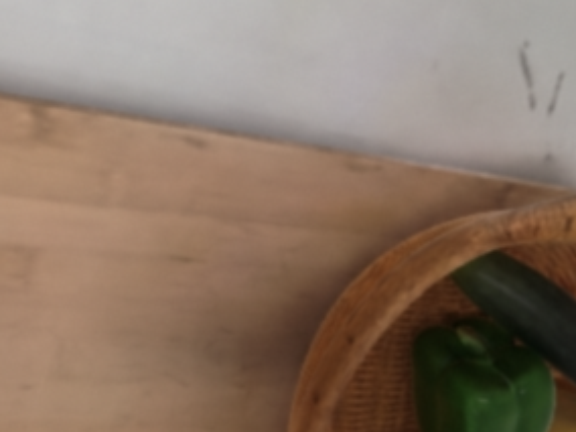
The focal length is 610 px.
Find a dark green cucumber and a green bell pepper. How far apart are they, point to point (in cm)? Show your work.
Dark green cucumber: pixel (546, 317), depth ≈ 33.2 cm
Green bell pepper: pixel (499, 414), depth ≈ 32.0 cm
Gap in the image plane ≈ 5.6 cm
Depth gap = 33.2 - 32.0 = 1.2 cm
Total distance = sqrt(gap in the image plane^2 + depth gap^2) = sqrt(5.6^2 + 1.2^2) = 5.7 cm
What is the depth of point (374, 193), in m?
0.35
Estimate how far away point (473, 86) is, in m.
0.38
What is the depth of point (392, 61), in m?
0.36
